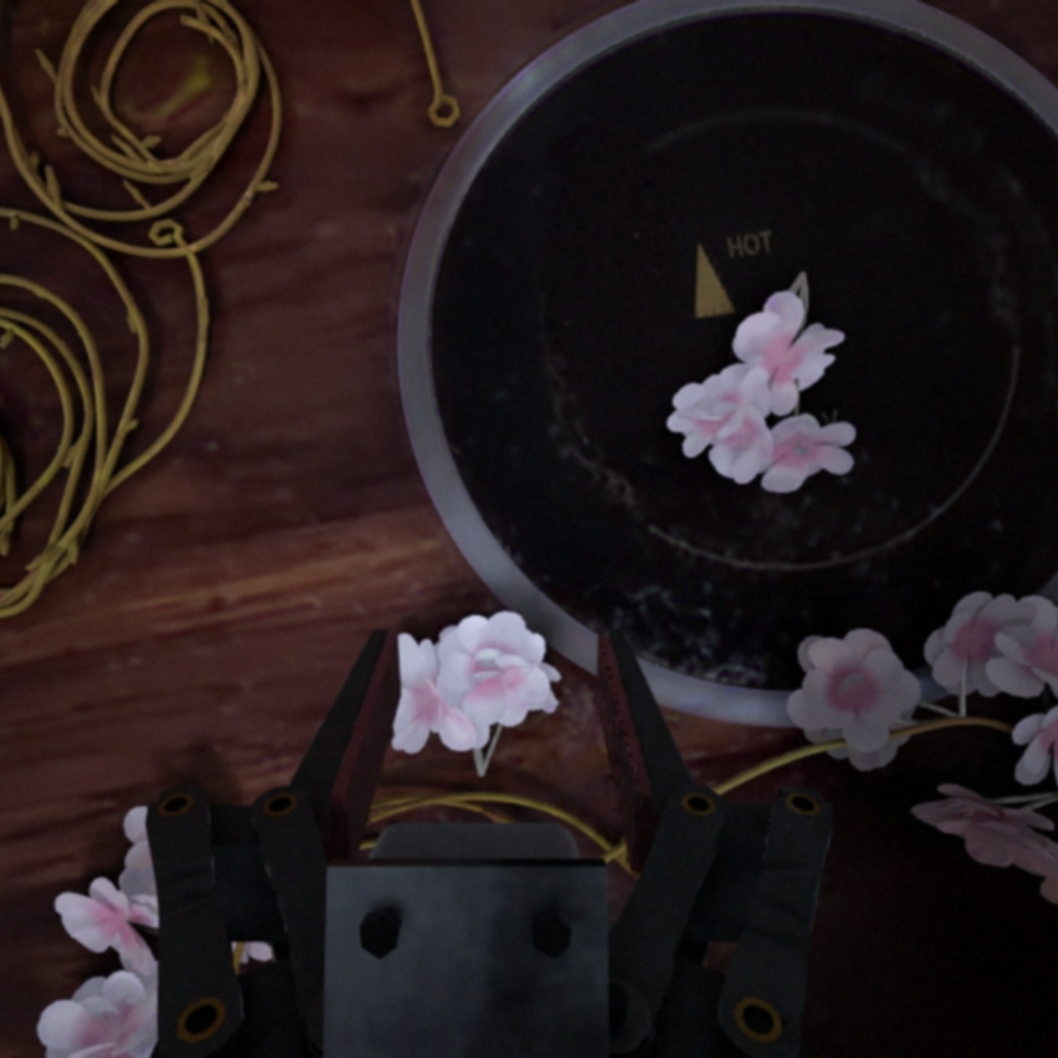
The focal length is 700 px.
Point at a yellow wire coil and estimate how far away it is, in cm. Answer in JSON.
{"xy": [197, 157], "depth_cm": 28.7}
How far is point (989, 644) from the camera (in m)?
0.26
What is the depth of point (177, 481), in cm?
28.9
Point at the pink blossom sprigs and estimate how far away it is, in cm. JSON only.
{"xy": [448, 697], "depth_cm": 25.4}
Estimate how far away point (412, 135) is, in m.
0.30
